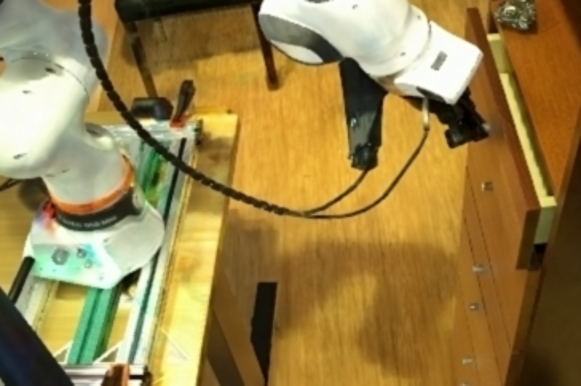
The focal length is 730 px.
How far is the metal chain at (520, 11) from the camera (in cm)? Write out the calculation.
Actual span ≈ 4.8 cm
Edge pixels: (496, 11), (535, 11)
Span in pixels = 535 - 496 = 39 px
Depth = focal length × actual span / span in pixels = 730 × 4.8 / 39 = 89.8 cm
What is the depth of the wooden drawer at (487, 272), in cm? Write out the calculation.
Actual span ≈ 34.6 cm
Edge pixels: (464, 183), (515, 381)
Span in pixels = √((515 - 464)² + (381 - 183)²) = 204 px
Depth = focal length × actual span / span in pixels = 730 × 34.6 / 204 = 123.8 cm
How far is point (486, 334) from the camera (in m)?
1.233
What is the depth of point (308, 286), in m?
1.982
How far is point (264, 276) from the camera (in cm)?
201.5
